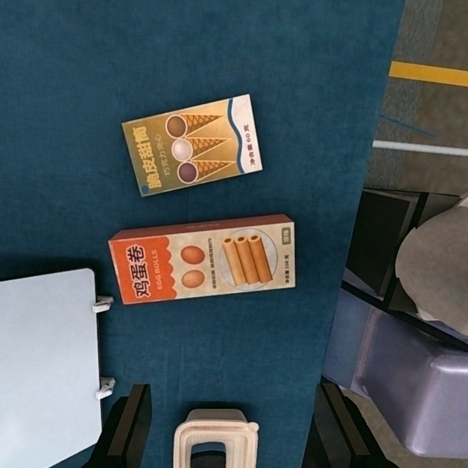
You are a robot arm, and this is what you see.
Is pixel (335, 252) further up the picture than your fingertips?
Yes
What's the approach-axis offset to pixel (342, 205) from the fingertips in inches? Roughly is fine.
Roughly 12 inches
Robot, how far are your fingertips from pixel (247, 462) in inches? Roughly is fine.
Roughly 17 inches
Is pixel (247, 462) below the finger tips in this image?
Yes
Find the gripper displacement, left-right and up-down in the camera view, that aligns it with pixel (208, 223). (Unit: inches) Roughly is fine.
1 inch left, 1 inch up
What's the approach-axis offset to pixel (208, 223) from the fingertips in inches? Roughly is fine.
Roughly 11 inches
